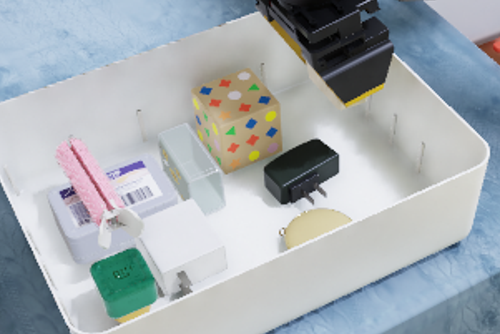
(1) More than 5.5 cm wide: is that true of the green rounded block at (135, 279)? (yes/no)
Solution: no
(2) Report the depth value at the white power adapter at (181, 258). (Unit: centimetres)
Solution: 69.7 cm
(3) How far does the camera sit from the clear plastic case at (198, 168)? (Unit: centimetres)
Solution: 73.9 cm
